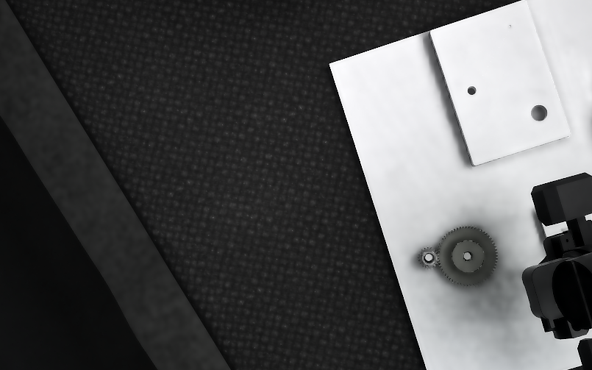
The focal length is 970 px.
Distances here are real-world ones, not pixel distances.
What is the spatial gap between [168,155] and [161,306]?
2.779ft

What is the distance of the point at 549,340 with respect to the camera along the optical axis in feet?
3.335

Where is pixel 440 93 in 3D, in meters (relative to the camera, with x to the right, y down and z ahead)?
(0.155, -0.097, 1.040)

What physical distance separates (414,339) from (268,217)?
20.3cm

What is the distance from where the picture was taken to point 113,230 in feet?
6.195

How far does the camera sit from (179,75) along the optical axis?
42.46 inches

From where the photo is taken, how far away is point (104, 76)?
1.088 meters

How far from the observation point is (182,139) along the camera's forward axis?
1075mm

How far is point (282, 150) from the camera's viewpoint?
106.2 cm

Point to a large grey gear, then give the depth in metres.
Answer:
[452,270], 1.020 metres

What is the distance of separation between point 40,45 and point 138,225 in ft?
2.699

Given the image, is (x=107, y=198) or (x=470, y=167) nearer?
(x=470, y=167)

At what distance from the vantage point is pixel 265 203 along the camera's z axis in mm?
1062

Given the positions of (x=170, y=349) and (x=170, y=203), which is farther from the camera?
(x=170, y=349)

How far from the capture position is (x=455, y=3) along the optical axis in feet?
3.441

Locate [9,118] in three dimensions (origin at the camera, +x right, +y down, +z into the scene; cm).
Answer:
(-56.5, -13.2, 192.1)

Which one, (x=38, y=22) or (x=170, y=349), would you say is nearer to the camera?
(x=38, y=22)
